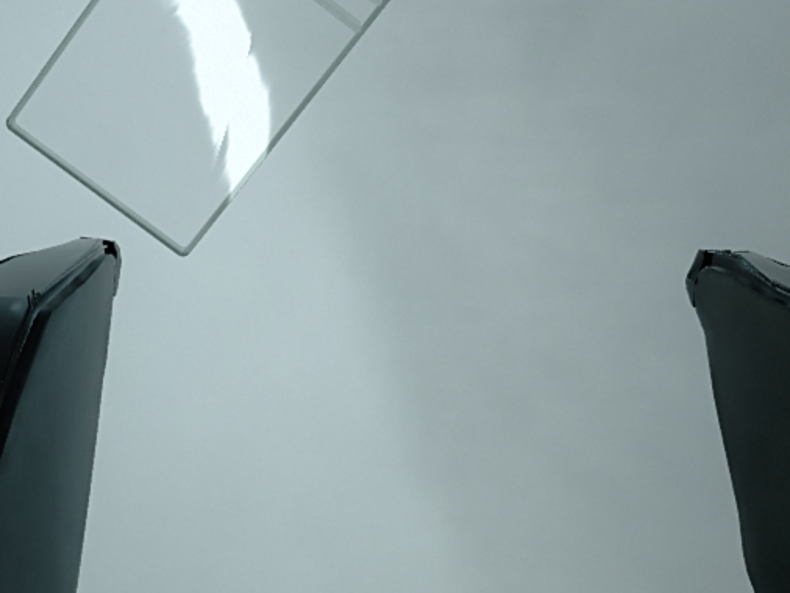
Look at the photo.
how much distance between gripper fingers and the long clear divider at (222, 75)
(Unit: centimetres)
It's 9.3 centimeters.
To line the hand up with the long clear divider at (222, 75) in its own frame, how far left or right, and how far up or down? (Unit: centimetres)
To center the long clear divider at (222, 75) on the tool axis, the gripper moves 2.4 centimeters to the left and 2.1 centimeters down.
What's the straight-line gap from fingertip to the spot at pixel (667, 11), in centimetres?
The gap is 10.6 centimeters.
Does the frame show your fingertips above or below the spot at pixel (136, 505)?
In the frame, the fingertips are above the spot at pixel (136, 505).
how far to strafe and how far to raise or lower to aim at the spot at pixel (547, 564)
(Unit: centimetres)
Go 3.8 centimeters to the right and 11.3 centimeters down.
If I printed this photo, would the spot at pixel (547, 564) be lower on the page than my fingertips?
Yes.
